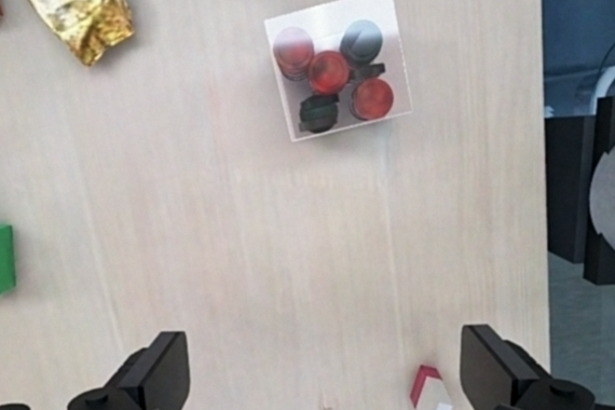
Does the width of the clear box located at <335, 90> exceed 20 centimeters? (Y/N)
N
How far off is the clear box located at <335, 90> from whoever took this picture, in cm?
31.2 centimeters
